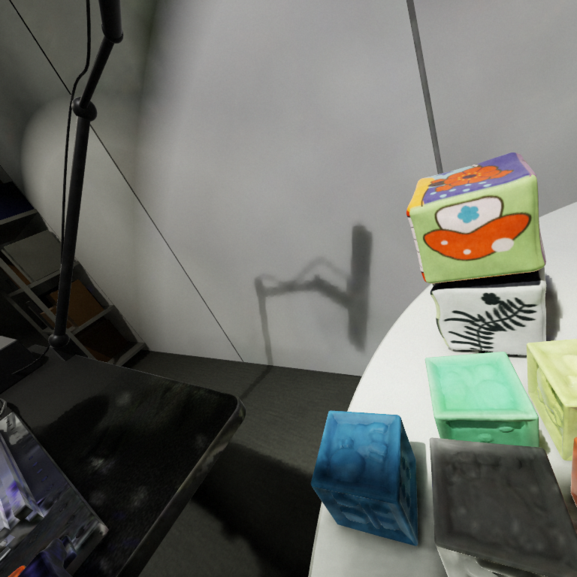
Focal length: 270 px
**The blue building block at (x=383, y=471) or the colourful cube at (x=453, y=224), farther from camera?**
colourful cube

**Pixel (x=411, y=411) or pixel (x=197, y=575), farther from camera?**
pixel (x=197, y=575)

**Pixel (x=499, y=536) or pixel (x=311, y=306), farther from camera?**
pixel (x=311, y=306)

